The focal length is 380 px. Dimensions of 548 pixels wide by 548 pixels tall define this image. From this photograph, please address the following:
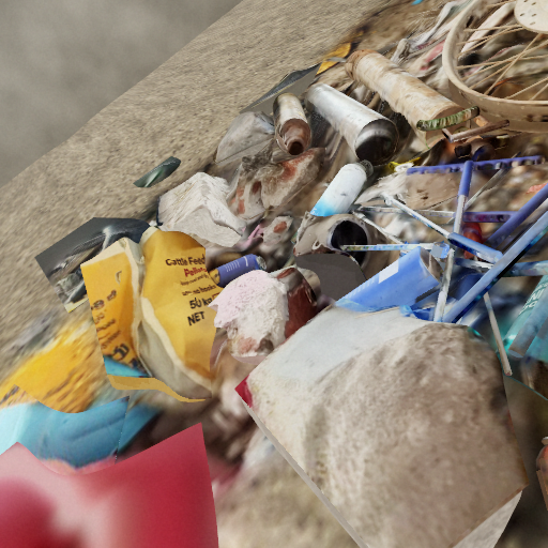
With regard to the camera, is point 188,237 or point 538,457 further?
point 188,237

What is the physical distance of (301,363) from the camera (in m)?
0.466

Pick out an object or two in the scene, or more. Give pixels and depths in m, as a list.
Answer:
- whitish-grey rock (189,199): 0.846 m
- dark green shard (146,183): 1.127 m
- beige spoked wheel (526,110): 0.594 m
- shiny steel tube (358,123): 0.756 m

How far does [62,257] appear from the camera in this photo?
105.7 centimetres

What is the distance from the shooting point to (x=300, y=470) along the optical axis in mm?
374

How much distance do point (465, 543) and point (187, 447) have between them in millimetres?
351

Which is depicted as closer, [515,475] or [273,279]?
[515,475]

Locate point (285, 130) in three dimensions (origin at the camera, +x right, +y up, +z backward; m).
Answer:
(0.026, 0.330, -0.871)

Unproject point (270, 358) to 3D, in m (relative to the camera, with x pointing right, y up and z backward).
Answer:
(-0.005, -0.112, -0.506)

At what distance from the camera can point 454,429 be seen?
311mm

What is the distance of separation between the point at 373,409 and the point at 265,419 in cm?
12.9

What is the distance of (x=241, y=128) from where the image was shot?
1.090 m

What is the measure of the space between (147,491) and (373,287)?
37.4cm

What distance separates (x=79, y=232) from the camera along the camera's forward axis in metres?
1.154

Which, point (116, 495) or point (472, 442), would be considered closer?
point (472, 442)

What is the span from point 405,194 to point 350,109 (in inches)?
10.95

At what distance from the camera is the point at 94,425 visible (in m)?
0.644

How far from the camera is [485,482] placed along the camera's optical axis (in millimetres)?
276
